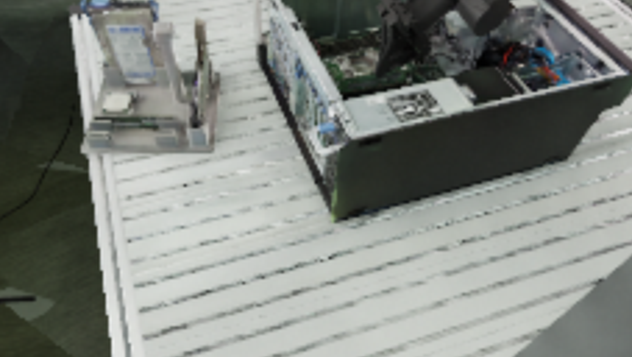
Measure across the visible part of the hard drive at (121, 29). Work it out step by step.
Physical span ≈ 14.6 cm
Endpoints: (119, 0), (127, 83)
Apparent span = √((127 - 119)² + (83 - 0)²) = 83 px
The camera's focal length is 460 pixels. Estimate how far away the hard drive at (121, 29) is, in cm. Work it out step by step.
Depth = focal length · physical span / apparent span = 460 · 14.6 / 83 = 80.9 cm
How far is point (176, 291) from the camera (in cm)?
64.0
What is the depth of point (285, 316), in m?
0.623
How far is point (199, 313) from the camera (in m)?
0.622
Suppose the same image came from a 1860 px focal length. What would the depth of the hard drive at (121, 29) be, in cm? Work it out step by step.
Depth = focal length · physical span / apparent span = 1860 · 14.6 / 83 = 327.2 cm
